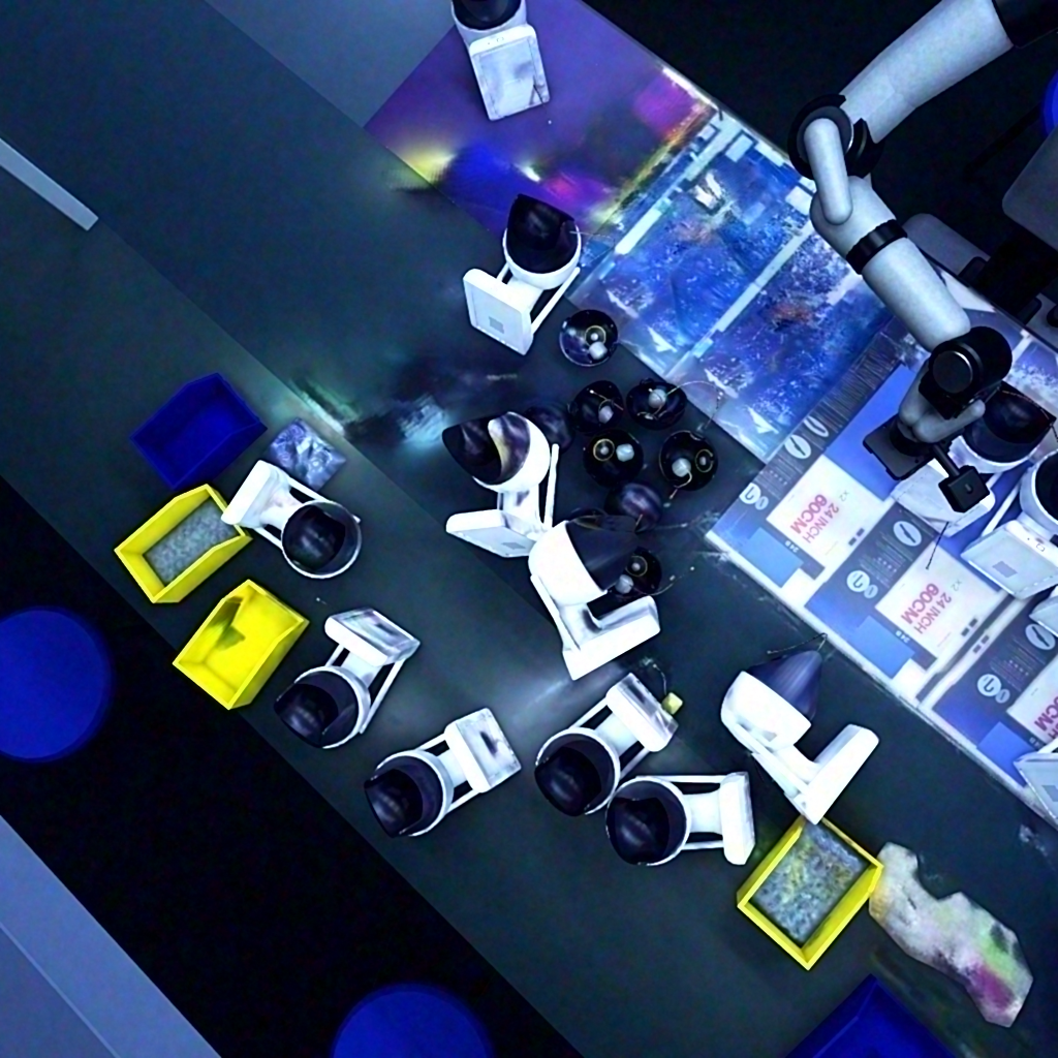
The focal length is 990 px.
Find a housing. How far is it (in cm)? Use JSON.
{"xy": [574, 568], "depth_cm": 132.3}
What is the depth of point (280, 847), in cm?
223.7
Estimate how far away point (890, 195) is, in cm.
225.5
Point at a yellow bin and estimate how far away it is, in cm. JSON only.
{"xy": [149, 557], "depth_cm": 155.9}
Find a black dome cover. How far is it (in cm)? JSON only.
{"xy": [678, 447], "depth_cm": 148.2}
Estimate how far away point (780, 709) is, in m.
1.313
